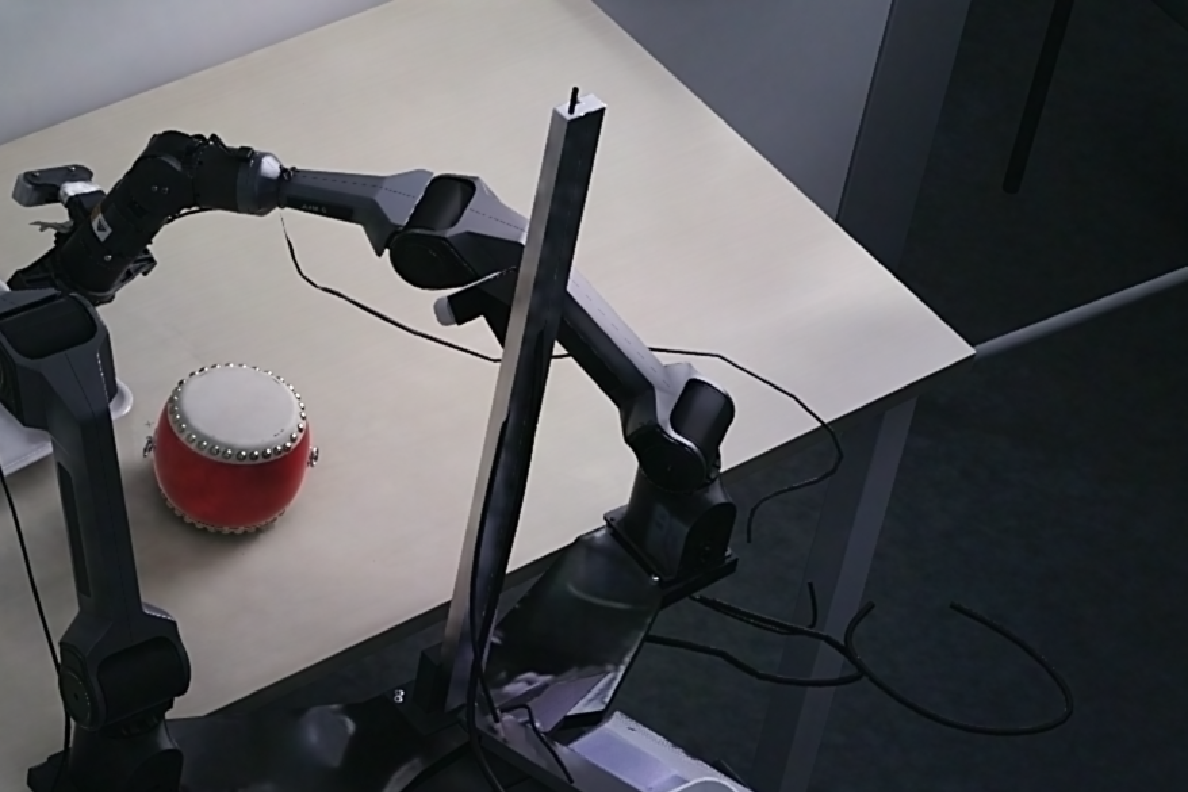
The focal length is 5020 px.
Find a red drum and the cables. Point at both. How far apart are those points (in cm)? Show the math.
Red drum: pixel (226, 455), depth: about 440.8 cm
Cables: pixel (843, 681), depth: about 449.4 cm
Gap in the image plane: about 58.3 cm
Depth gap = 449.4 - 440.8 = 8.6 cm
Total distance = sqrt(gap in the image plane^2 + depth gap^2) = sqrt(58.3^2 + 8.6^2) = 58.9 cm
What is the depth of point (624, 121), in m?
4.977
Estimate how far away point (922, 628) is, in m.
5.607
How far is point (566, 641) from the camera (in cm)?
442.1
